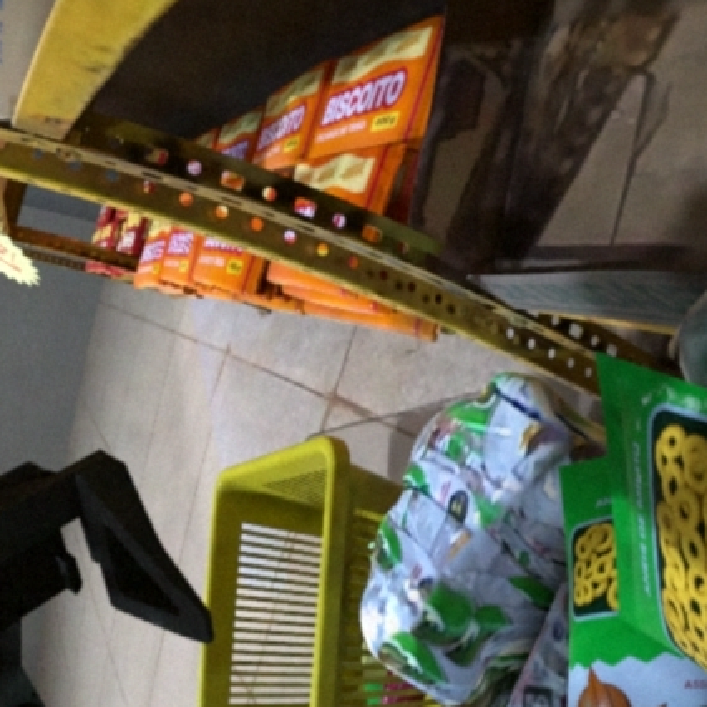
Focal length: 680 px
Prompt: How much distance lies between the surface at 508,196 and the yellow steel rack at 312,224, point to point? Measure in millimeters.
Response: About 163 mm

Prompt: Say how far the yellow shopping basket at 337,490 is from the surface at 382,618. Measure in millimeters.
Response: About 125 mm

Prompt: I want to know how far the yellow steel rack at 312,224 is from the camera. Measure in millimeters.
Response: About 406 mm

Prompt: What's the distance to the yellow shopping basket at 337,490 from the camera position? Measure in millimeters.
Response: About 605 mm

Prompt: Say which is more distant from the camera: the surface at 382,618 or the surface at 296,530.
Response: The surface at 296,530

Prompt: Is the surface at 266,214 out past 1000 mm from the camera? Write 1 for yes and 0 for no.
Response: 0

